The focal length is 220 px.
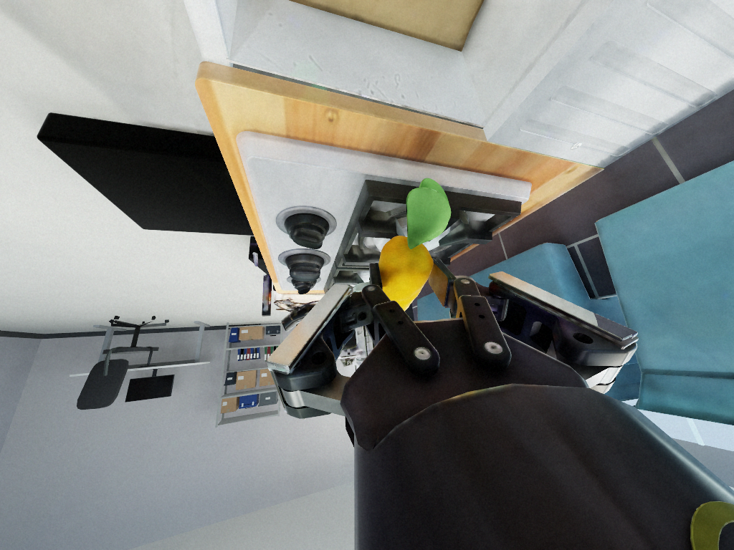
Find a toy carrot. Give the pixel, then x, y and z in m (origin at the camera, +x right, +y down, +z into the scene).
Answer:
[423,204], at (0.031, -0.039, 0.122)

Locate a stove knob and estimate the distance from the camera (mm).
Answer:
[298,266], 241 mm

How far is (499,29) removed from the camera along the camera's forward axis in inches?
5.38

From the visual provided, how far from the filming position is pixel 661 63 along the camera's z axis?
0.353 feet

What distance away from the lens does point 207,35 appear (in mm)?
93

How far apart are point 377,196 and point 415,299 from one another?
0.349 meters

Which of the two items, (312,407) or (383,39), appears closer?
(312,407)

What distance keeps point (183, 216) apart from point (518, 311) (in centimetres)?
121.1

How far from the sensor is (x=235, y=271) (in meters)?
1.823

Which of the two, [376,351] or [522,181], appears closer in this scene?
[376,351]

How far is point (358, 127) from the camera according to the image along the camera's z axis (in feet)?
0.407

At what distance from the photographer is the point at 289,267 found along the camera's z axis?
0.252 m

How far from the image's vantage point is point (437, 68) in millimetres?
151

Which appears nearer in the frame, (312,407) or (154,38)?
(312,407)

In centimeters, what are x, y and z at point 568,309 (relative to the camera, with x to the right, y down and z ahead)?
(8.7, 1.5, 9.5)

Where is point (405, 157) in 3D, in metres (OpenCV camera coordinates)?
(0.026, -0.080, 0.147)

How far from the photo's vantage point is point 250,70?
0.108 meters

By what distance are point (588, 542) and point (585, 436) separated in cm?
1.4

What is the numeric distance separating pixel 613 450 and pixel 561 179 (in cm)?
22.3
